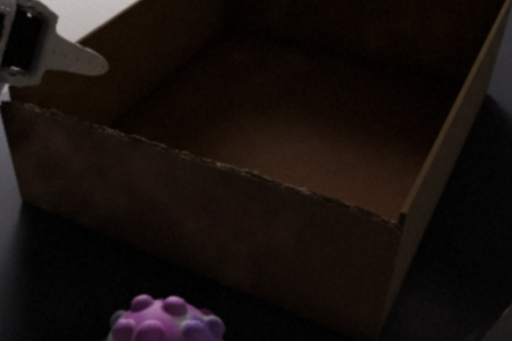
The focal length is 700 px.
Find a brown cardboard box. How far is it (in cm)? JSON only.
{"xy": [240, 102], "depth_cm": 56.4}
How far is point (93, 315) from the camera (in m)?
0.39
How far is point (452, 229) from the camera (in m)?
0.44
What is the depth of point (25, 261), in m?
0.43
